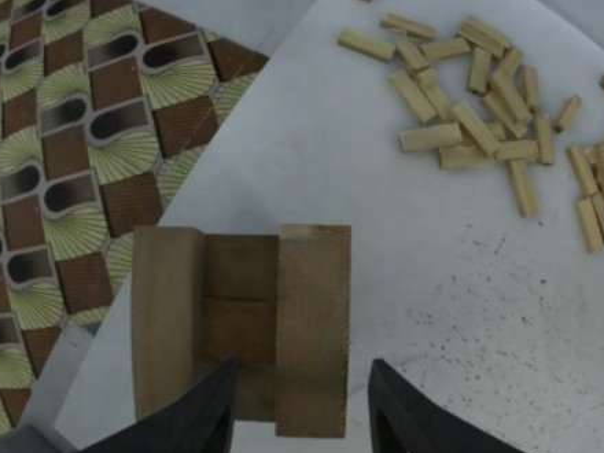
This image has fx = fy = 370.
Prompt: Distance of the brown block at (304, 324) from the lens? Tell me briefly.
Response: 11 centimetres or so.

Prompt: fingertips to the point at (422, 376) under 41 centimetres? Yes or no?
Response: Yes

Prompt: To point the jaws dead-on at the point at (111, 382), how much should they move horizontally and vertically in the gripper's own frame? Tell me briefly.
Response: Go 16 centimetres to the left and 14 centimetres down.

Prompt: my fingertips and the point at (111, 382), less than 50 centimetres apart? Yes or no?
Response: Yes

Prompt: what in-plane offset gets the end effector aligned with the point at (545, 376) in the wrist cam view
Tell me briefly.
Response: Translate 21 centimetres to the right and 14 centimetres down.

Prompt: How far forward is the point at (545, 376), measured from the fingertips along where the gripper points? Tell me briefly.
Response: That'd be 11 centimetres.

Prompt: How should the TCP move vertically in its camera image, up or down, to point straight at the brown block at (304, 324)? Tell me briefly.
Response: Move the hand up.

